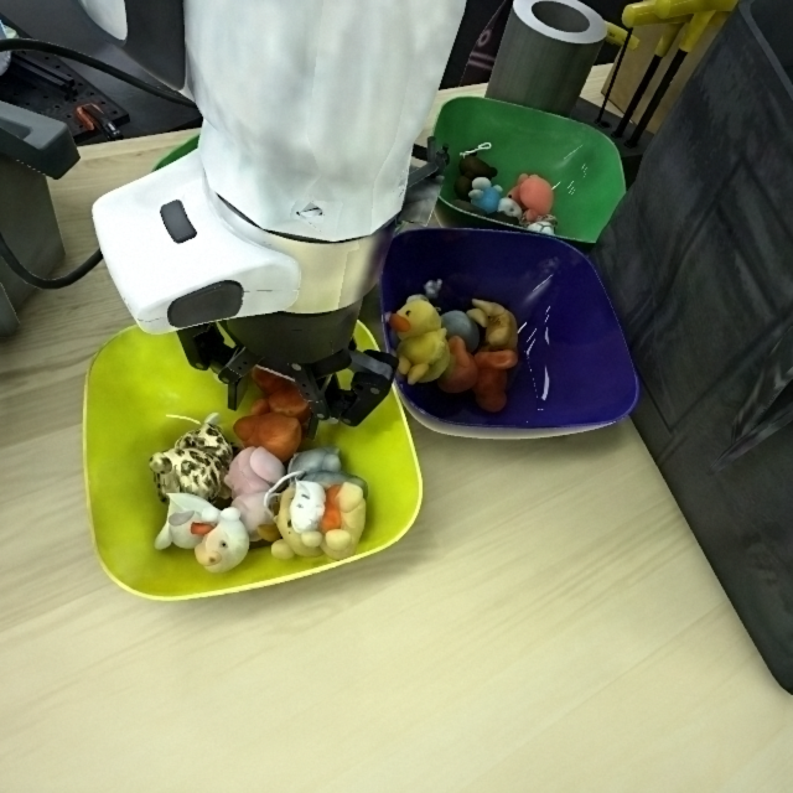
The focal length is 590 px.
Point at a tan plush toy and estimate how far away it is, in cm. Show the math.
Position in the image: (314, 527)
Edge pixels: (274, 519), (365, 519)
Apparent size = 365 - 274 = 91 px
Real size: about 6.1 cm
Distance = focal length * real size / apparent size = 590 * 6.1 / 91 = 39.5 cm
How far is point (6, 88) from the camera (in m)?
0.79
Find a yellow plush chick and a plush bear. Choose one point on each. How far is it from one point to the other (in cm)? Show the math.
Yellow plush chick: at (416, 314), depth: about 47.2 cm
Plush bear: at (491, 203), depth: about 61.4 cm
Gap in the image plane: about 15.7 cm
Depth gap = 61.4 - 47.2 = 14.2 cm
Distance = sqrt(gap in the image plane^2 + depth gap^2) = sqrt(15.7^2 + 14.2^2) = 21.2 cm
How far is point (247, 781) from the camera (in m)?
0.34
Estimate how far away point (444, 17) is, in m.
0.18
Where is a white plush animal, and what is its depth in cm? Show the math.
Position in the image: (217, 543)
Edge pixels: (166, 522), (248, 548)
Apparent size = sqrt((248 - 166)^2 + (548 - 522)^2) = 86 px
Real size: about 5.4 cm
Distance = focal length * real size / apparent size = 590 * 5.4 / 86 = 37.0 cm
